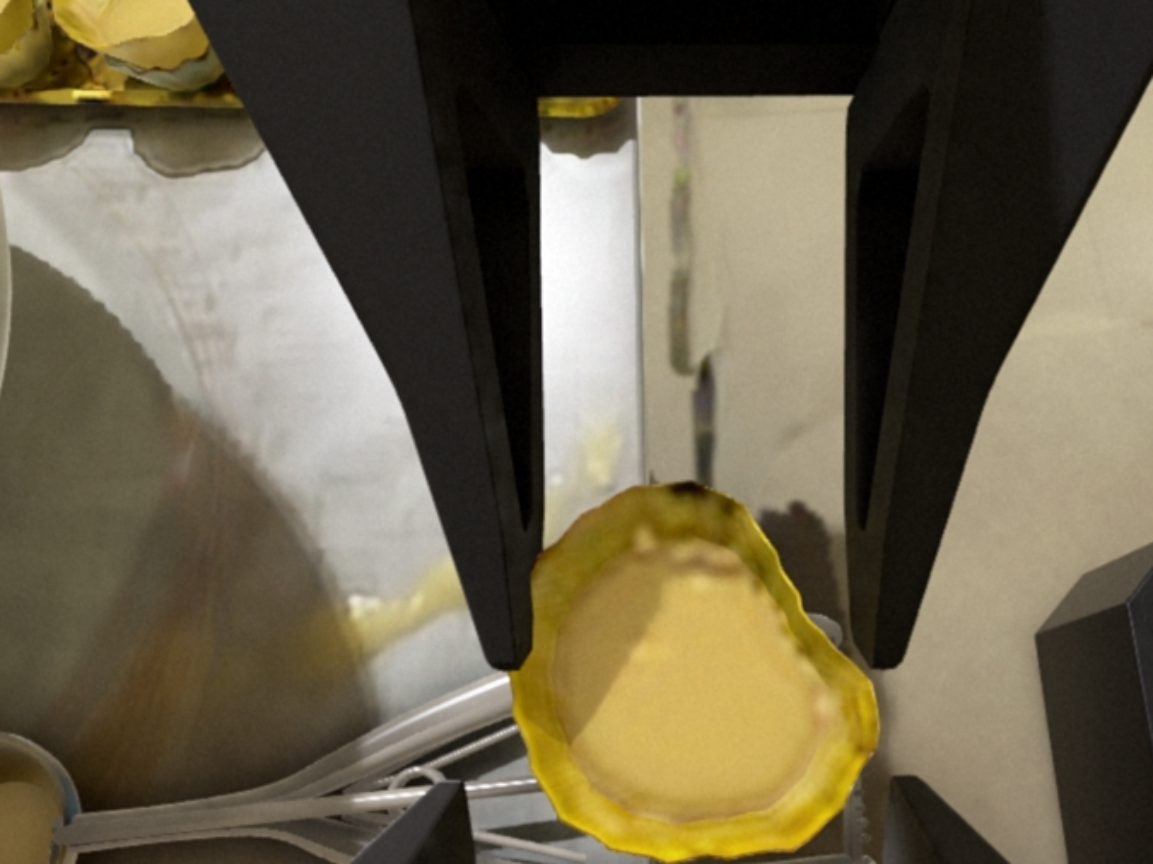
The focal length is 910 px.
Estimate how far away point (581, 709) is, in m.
0.110
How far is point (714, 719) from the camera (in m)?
0.110
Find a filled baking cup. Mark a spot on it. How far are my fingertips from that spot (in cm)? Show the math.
Where the fingertips would meet: at (679, 819), depth ≈ 10.5 cm
Filled baking cup: at (673, 641), depth ≈ 11.3 cm
Forward = object depth - fingertip depth = 11.3 - 10.5 = 0.8 cm
Right of the fingertips ≈ -0.1 cm
Down from the fingertips ≈ -1.9 cm
Distance = sqrt(forward^2 + right^2 + down^2) = sqrt(0.8^2 + (-0.1)^2 + (-1.9)^2) = 2.1 cm
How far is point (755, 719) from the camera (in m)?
0.110
